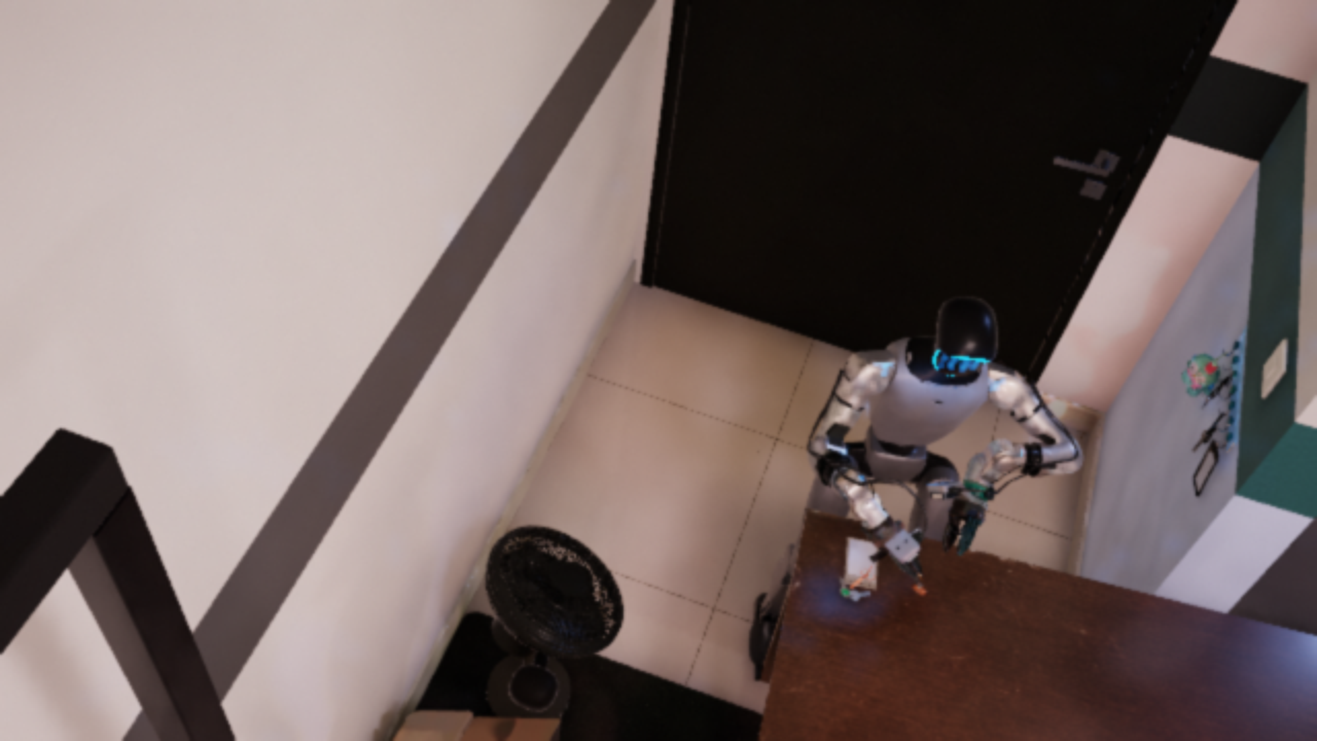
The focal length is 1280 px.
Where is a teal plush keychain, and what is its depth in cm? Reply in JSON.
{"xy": [1196, 381], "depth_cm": 281.6}
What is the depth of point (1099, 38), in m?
2.964
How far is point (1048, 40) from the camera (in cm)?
301.2
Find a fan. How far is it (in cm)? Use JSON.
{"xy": [534, 608], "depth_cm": 273.5}
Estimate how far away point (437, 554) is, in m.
2.935
